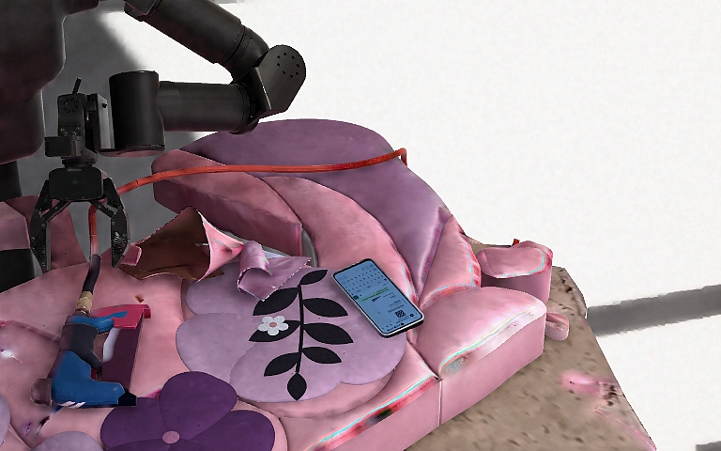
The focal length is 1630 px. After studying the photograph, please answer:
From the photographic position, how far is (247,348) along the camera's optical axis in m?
2.452

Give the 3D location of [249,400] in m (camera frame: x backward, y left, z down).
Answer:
(-2.378, 0.162, 0.255)

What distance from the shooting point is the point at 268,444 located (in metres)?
2.281

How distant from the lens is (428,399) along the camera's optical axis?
239.5 centimetres

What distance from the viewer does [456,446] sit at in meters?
2.422

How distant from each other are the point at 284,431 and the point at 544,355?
484mm

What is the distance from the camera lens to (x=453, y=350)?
2432 millimetres

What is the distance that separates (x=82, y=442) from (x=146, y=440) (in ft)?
0.297

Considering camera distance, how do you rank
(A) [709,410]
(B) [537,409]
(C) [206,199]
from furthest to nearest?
(A) [709,410] > (C) [206,199] > (B) [537,409]

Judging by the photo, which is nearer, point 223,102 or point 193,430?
point 193,430

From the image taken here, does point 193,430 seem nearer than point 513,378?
Yes

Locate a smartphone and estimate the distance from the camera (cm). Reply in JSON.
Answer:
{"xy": [367, 291], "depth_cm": 253.0}

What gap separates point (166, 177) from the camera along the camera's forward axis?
2586mm

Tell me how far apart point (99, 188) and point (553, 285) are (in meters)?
0.781

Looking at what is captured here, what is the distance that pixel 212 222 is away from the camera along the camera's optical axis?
2.829 m

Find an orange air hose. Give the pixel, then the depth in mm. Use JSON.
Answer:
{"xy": [281, 167], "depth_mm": 2699}

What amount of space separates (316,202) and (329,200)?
0.022 metres

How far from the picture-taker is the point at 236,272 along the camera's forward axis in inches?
102.31

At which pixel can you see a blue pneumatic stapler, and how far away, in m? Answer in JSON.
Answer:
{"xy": [83, 363], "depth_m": 2.366}

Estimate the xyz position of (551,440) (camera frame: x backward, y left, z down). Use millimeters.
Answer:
(-2433, -285, 320)
